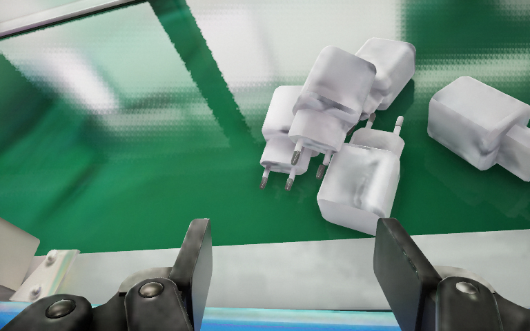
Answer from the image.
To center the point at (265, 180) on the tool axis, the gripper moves 1 cm to the left and 2 cm down.
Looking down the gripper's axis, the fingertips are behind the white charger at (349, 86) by 11 cm.
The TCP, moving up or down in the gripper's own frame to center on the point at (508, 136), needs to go 2 cm up.
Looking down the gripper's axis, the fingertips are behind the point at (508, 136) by 7 cm.
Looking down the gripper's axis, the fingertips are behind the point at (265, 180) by 11 cm.
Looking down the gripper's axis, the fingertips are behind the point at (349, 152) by 9 cm.
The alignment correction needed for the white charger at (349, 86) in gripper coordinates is 4 cm to the right and 4 cm up.
